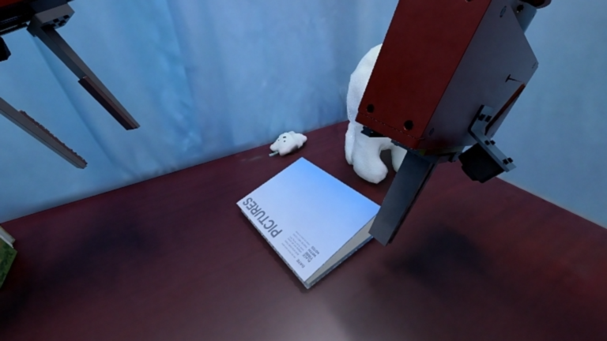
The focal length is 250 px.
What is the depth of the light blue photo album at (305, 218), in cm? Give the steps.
Real span ≈ 12.3 cm
Opposite edges: (271, 247), (346, 185)
Span in pixels = sqrt((346 - 271)^2 + (247 - 185)^2) = 97 px
Distance from the camera = focal length * real span / span in pixels = 250 * 12.3 / 97 = 31.7 cm
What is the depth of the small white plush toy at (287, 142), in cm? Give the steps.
Real span ≈ 7.4 cm
Opposite edges: (271, 149), (304, 135)
Span in pixels = sqrt((304 - 271)^2 + (149 - 135)^2) = 36 px
Distance from the camera = focal length * real span / span in pixels = 250 * 7.4 / 36 = 51.4 cm
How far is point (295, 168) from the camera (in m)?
0.376
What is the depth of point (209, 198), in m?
0.392
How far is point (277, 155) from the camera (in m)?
0.491
